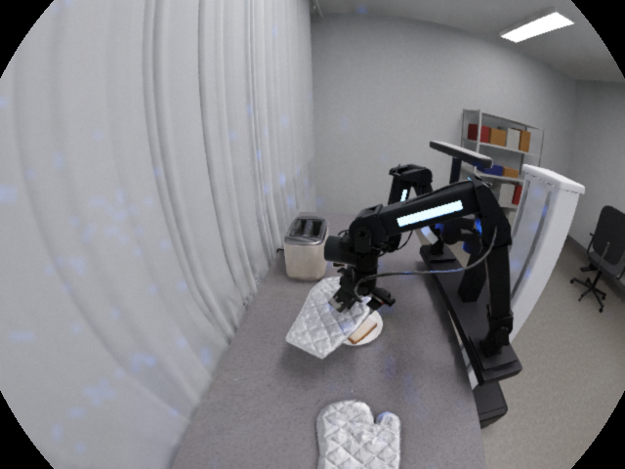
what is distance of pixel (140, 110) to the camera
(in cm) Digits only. 30.9
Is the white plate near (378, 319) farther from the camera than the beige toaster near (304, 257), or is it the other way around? beige toaster
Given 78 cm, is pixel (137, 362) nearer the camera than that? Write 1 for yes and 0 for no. 1
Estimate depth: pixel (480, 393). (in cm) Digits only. 84.3
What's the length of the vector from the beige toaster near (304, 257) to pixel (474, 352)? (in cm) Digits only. 66.5
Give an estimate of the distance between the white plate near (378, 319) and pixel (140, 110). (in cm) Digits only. 84.7
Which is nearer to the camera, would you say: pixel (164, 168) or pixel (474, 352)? pixel (164, 168)
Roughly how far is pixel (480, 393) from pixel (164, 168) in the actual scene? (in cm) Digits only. 158.8
